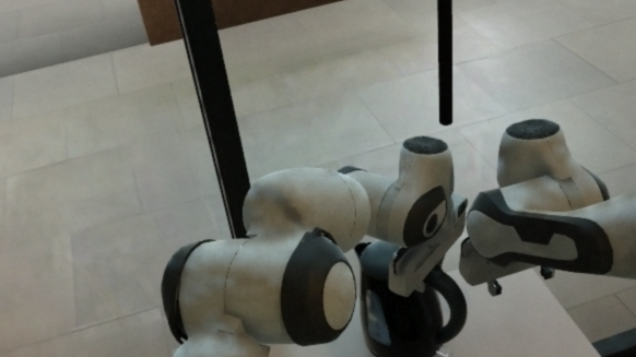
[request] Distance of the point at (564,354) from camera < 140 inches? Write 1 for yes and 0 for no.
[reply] 1
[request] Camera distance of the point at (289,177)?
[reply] 31.3 inches
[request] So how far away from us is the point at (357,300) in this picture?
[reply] 61.8 inches
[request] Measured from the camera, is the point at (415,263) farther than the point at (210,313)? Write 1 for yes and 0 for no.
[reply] 1
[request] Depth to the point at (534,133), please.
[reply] 37.2 inches
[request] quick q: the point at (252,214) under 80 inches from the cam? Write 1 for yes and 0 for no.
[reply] 1
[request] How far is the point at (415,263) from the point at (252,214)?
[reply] 18.2 inches
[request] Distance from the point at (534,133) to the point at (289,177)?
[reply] 14.0 inches
